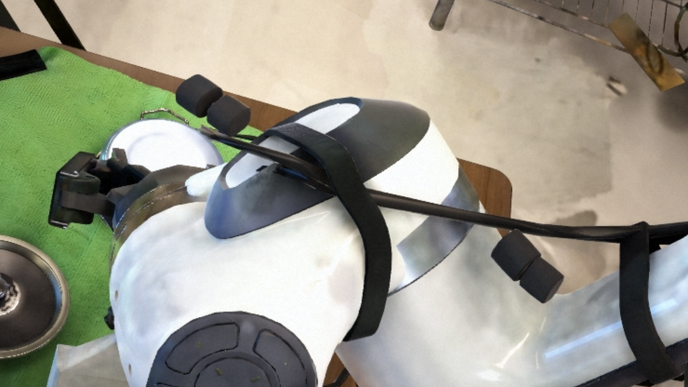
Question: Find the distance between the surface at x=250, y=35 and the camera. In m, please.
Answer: ~2.25 m

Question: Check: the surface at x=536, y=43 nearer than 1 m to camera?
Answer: No

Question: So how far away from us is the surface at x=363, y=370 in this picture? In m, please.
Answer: ~0.69 m

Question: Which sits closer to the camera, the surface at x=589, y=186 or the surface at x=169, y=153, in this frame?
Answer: The surface at x=169, y=153

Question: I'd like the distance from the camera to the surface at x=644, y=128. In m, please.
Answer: ~2.36 m

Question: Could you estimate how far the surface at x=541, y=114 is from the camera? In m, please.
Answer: ~2.31 m

